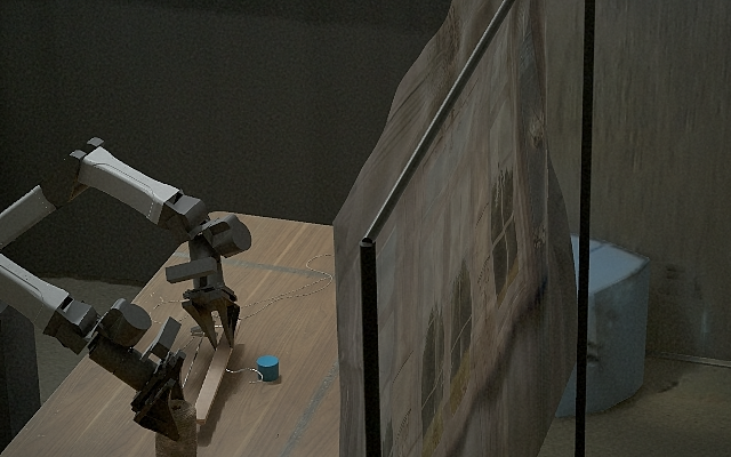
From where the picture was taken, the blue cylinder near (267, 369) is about 381 cm away.
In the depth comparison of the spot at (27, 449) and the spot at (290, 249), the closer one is the spot at (27, 449).
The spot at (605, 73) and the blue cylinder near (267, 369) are 184 cm apart.
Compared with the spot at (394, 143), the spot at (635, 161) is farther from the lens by 241 cm.
